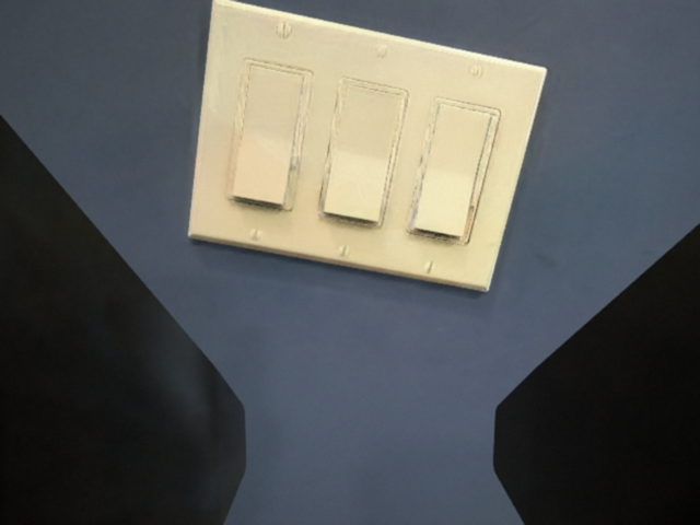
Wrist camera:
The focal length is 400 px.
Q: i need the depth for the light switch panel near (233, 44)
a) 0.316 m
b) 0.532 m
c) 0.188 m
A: c
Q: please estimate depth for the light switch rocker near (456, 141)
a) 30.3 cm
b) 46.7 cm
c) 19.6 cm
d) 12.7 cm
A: c
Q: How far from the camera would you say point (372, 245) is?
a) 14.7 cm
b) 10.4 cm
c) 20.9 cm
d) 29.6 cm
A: c
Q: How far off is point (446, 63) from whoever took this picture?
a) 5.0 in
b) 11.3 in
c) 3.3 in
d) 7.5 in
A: d
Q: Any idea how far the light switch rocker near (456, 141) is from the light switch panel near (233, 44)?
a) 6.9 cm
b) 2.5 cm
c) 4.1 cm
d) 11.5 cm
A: d
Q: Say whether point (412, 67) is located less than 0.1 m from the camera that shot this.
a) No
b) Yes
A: a
